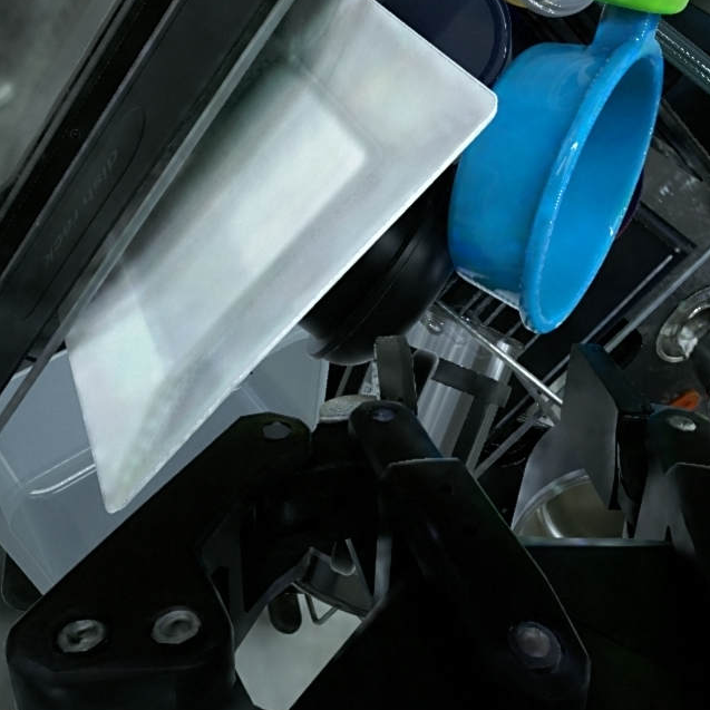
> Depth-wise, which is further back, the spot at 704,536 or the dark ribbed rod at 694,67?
dark ribbed rod at 694,67
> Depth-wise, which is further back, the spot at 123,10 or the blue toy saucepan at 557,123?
spot at 123,10
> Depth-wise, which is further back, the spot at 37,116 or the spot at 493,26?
spot at 37,116
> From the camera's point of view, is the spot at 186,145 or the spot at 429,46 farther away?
spot at 186,145
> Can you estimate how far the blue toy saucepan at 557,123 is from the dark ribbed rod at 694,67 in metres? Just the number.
0.071
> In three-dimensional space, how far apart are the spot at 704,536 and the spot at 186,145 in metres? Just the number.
0.218
